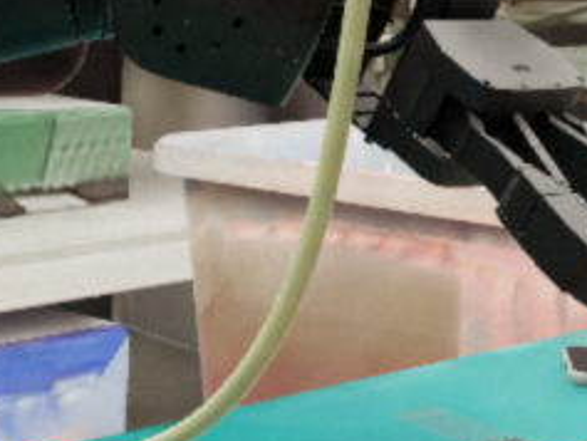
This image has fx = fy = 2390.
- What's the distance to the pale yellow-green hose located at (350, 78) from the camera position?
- 2.9 feet
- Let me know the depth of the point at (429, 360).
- 6.6 feet
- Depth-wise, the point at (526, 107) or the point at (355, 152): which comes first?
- The point at (526, 107)
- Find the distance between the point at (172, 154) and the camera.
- 7.1 feet
